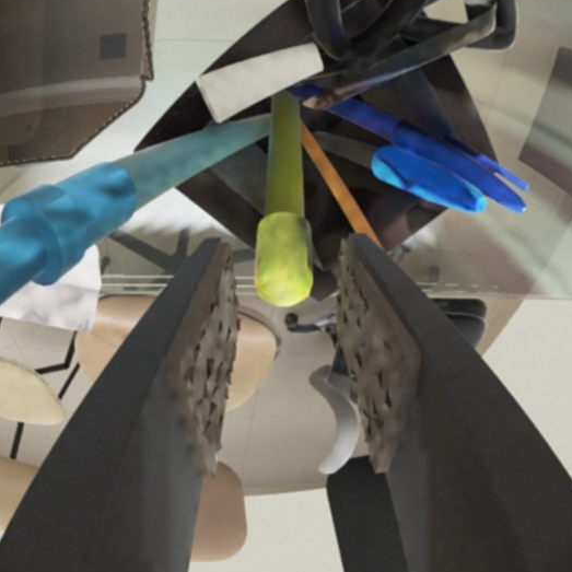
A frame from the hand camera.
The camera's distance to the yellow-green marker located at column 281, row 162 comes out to 9.6 centimeters.
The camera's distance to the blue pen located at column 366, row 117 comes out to 9.9 centimeters.
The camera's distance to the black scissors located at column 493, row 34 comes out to 5.5 centimeters.
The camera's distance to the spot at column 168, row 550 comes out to 2.8 centimeters.
